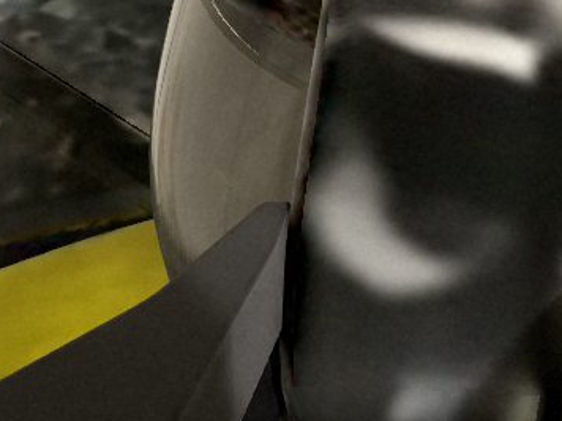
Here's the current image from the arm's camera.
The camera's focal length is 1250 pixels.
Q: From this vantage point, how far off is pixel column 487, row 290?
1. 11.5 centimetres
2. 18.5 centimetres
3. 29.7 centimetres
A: 1.
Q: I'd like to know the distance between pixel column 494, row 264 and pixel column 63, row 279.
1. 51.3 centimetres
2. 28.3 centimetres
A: 2.
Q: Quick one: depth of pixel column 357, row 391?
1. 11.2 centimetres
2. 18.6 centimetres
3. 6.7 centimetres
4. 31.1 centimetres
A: 1.
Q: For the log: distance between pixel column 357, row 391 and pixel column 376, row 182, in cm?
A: 2.1 centimetres
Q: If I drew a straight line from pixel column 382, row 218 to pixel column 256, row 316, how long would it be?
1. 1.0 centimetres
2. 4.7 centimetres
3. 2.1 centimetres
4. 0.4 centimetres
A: 3.
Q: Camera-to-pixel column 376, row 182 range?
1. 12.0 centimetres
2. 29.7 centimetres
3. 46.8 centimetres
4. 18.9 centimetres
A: 1.
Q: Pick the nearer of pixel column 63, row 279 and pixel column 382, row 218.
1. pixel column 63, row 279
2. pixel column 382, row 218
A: 2.
